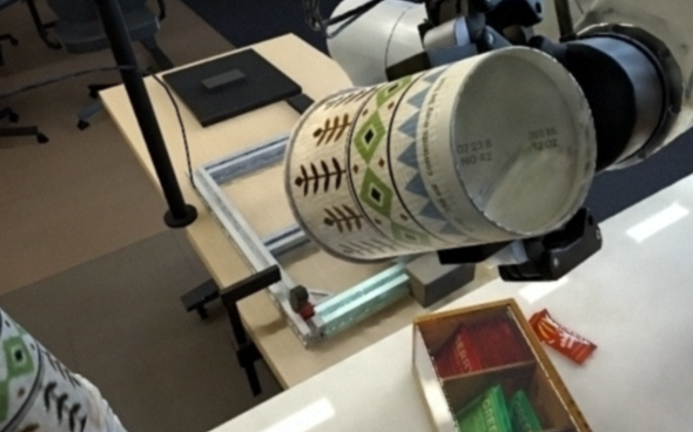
The nearer to the camera, of the closed black laptop at [266, 93] and the wooden tea bag box at [500, 407], is the wooden tea bag box.
The nearer to the camera, of the red sachet at [543, 326] and the surface at [138, 322], is the red sachet at [543, 326].
The nearer to the camera, of the surface at [80, 308] and the surface at [399, 190], is the surface at [399, 190].
